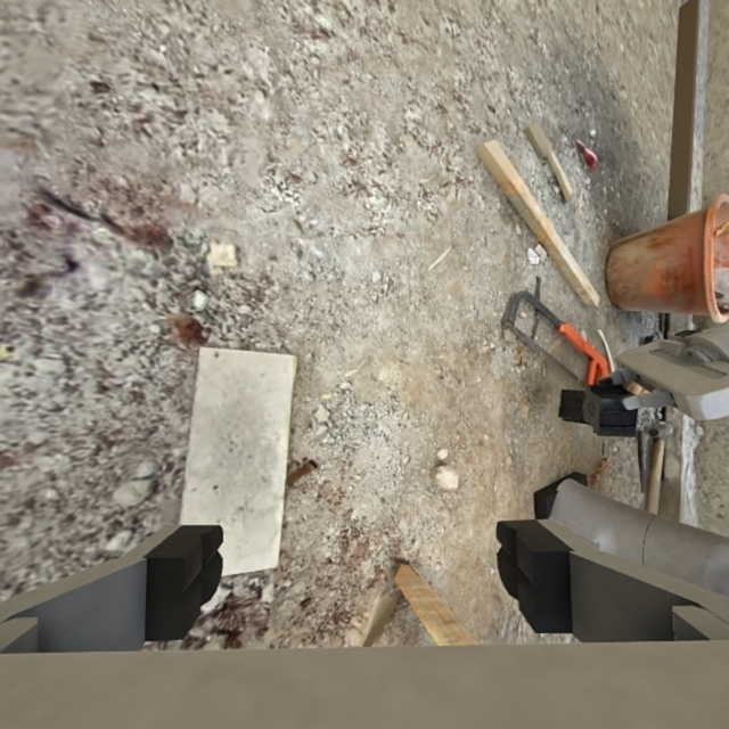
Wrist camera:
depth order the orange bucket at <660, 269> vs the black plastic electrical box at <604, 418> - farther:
the orange bucket
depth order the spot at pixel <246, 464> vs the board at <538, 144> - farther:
the board at <538, 144>
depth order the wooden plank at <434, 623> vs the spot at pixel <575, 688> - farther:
the wooden plank at <434, 623>
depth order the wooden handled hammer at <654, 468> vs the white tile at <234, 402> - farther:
the wooden handled hammer
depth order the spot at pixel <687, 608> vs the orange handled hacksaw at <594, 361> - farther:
the orange handled hacksaw at <594, 361>
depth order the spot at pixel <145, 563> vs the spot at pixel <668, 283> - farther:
the spot at pixel <668, 283>
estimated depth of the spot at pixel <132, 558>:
0.06 metres
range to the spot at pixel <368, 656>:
0.03 metres
